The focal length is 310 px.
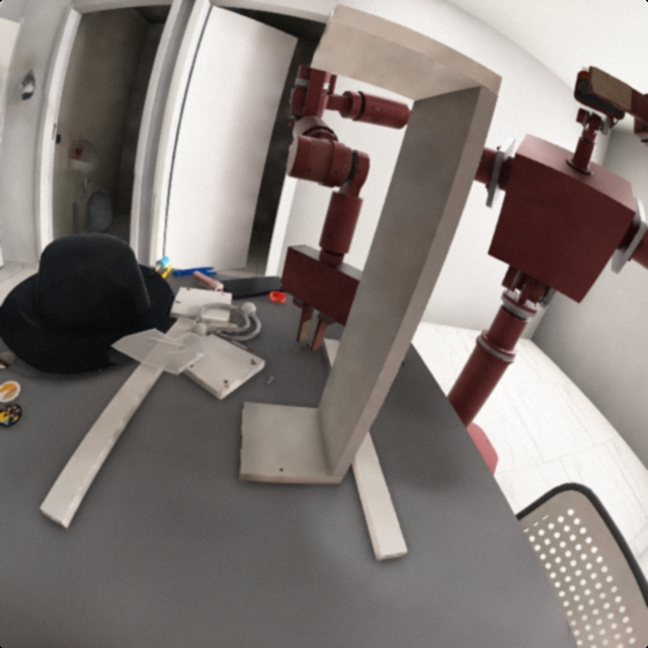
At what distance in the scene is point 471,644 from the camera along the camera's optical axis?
164mm

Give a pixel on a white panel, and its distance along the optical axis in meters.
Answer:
(218, 378), 0.408 meters

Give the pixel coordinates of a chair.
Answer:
(592, 512)

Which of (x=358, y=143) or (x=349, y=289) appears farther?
(x=358, y=143)

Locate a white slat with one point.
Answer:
(99, 440)

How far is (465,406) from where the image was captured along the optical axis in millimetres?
931

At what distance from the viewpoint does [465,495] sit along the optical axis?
339mm

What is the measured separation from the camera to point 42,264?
0.371 m

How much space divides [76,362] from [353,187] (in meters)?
0.462

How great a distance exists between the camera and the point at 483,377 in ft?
2.861

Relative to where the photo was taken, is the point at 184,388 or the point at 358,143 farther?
the point at 358,143

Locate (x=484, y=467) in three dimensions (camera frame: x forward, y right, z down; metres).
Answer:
(0.388, 0.235, 0.210)

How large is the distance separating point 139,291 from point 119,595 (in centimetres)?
45.2

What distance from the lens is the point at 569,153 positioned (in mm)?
492

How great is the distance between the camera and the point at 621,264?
1.518 feet

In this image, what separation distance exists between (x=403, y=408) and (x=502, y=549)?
26.2 centimetres

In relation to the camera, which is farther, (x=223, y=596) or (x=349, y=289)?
(x=349, y=289)

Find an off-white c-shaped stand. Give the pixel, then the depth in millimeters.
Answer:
[373, 359], 262 millimeters

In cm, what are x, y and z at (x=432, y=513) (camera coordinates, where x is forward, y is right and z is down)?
(30.9, 12.8, 22.4)

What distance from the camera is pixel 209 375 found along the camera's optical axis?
1.337ft

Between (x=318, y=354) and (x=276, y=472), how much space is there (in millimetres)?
261
